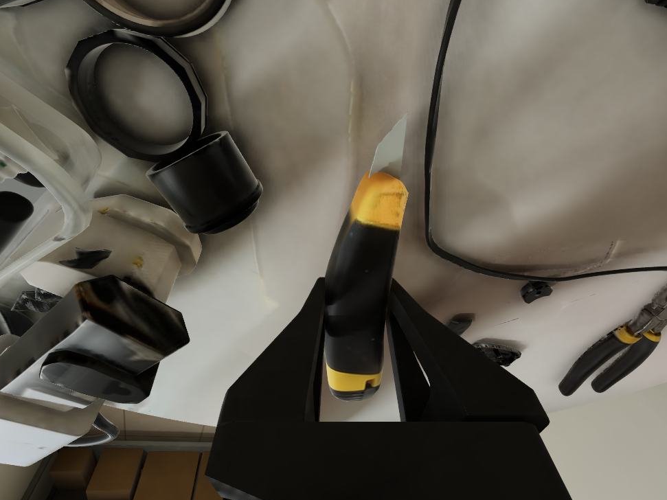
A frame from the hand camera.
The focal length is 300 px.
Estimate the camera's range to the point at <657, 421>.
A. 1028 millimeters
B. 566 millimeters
A
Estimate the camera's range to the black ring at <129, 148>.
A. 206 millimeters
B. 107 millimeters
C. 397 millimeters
B
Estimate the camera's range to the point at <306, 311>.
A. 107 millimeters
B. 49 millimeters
A
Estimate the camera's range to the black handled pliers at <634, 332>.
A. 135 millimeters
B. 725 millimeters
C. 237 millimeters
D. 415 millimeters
C
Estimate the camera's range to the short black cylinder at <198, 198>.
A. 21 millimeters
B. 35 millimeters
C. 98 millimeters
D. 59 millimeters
C
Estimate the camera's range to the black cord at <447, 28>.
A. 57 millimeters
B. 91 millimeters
B
